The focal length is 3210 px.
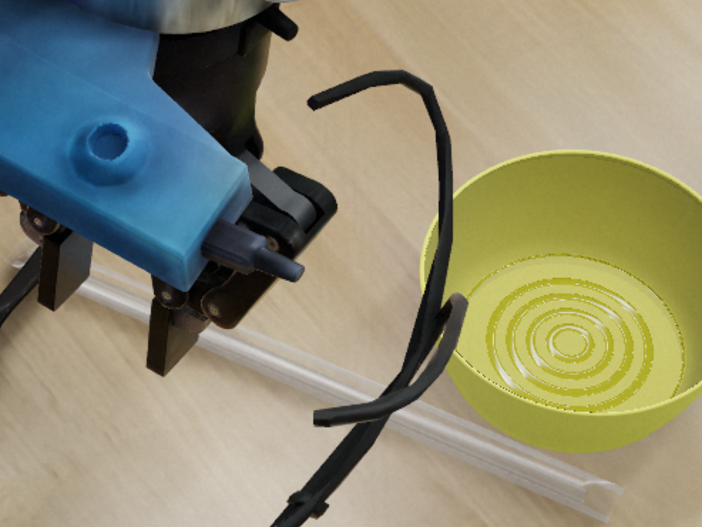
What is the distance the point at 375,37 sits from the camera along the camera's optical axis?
128.4 cm

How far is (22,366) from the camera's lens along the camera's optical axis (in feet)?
3.850

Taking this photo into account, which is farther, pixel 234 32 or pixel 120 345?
pixel 120 345

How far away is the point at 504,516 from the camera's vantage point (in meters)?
1.149

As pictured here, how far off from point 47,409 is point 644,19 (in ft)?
1.007

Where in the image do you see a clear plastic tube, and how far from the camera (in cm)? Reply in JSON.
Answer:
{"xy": [585, 494], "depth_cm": 114.9}

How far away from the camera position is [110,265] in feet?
3.953

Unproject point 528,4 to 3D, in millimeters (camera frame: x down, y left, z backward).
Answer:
(-105, -72, -1301)

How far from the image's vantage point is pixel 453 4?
1298 millimetres

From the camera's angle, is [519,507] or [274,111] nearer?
[519,507]

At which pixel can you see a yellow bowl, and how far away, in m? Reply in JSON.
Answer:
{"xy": [574, 306], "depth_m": 1.199}

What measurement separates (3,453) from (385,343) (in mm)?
148

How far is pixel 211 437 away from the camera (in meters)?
1.161

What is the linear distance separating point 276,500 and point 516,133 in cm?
19.9

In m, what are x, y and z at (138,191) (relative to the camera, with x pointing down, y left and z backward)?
(-0.020, 0.059, -0.894)

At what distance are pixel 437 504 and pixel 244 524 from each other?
0.070m

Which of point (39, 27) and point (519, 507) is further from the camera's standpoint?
point (519, 507)

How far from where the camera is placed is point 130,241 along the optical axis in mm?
896

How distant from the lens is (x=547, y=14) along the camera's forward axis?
1.298 meters
